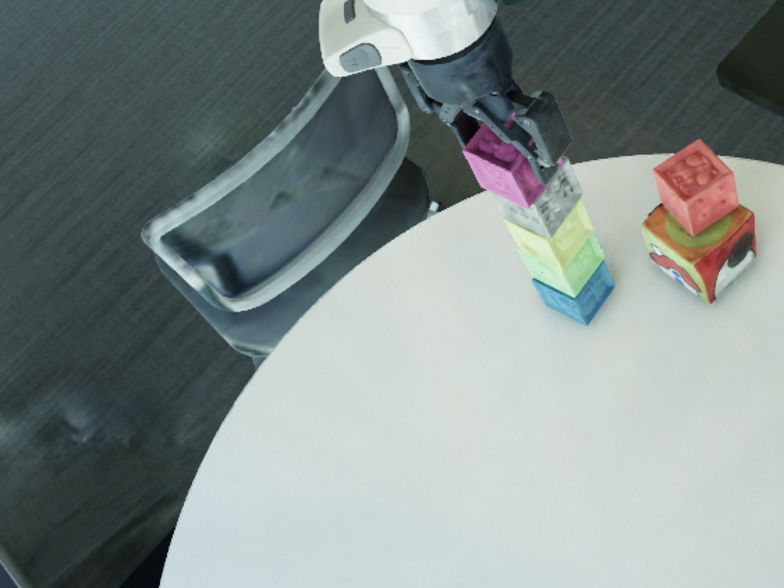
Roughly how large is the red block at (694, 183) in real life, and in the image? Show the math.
True size ≈ 7.5 cm
Opposite edges: (675, 154), (718, 219)
Size in the image = sqrt((718 - 675)^2 + (219 - 154)^2) = 78 px
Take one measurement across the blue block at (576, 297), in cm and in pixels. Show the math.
True size ≈ 7.1 cm
Opposite edges: (546, 305), (612, 288)
Size in the image = sqrt((612 - 546)^2 + (305 - 288)^2) = 68 px
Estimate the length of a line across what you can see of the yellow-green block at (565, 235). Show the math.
True size ≈ 7.4 cm
Opposite edges: (519, 247), (594, 228)
Size in the image = sqrt((594 - 519)^2 + (247 - 228)^2) = 77 px
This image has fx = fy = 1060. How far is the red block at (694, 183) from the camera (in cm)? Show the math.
Distance = focal length * true size / size in the image = 1060 * 7.5 / 78 = 101.9 cm
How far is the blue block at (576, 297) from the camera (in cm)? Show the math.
Distance = focal length * true size / size in the image = 1060 * 7.1 / 68 = 110.7 cm
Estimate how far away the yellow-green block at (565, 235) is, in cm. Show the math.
Distance = focal length * true size / size in the image = 1060 * 7.4 / 77 = 101.9 cm
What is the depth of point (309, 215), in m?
1.59
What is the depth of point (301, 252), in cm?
163.9
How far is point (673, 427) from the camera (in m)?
0.99
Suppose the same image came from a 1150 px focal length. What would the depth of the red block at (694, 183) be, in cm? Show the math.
Distance = focal length * true size / size in the image = 1150 * 7.5 / 78 = 110.6 cm
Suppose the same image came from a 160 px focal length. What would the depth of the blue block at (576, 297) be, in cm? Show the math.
Distance = focal length * true size / size in the image = 160 * 7.1 / 68 = 16.7 cm
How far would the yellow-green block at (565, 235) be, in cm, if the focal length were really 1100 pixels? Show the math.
Distance = focal length * true size / size in the image = 1100 * 7.4 / 77 = 105.7 cm
